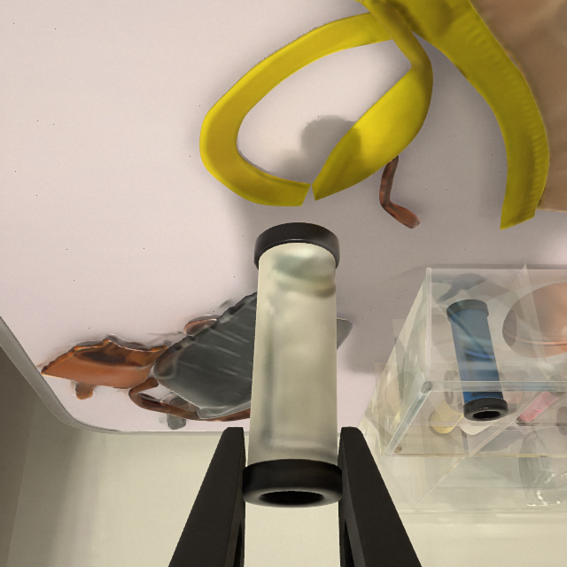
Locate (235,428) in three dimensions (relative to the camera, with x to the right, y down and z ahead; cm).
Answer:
(-0.8, 2.5, 11.6)

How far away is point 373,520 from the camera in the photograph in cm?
9.6

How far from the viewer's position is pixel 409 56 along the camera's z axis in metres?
0.17

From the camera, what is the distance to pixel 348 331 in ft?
1.07

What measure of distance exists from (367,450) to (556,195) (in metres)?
0.15

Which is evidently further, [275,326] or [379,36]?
[379,36]

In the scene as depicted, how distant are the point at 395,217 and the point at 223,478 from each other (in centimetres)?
15.1

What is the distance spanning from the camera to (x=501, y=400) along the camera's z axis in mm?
273

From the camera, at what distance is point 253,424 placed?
4.72 inches

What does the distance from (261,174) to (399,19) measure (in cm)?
7.5

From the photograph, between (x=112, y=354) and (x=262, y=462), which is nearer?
(x=262, y=462)

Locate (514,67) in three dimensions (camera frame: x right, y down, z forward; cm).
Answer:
(6.0, -5.6, 17.1)

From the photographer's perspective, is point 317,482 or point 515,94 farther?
point 515,94

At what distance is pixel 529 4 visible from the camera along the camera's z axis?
0.16 meters

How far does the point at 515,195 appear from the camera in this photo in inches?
8.63

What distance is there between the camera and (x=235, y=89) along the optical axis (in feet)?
0.60

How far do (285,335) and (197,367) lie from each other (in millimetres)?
220
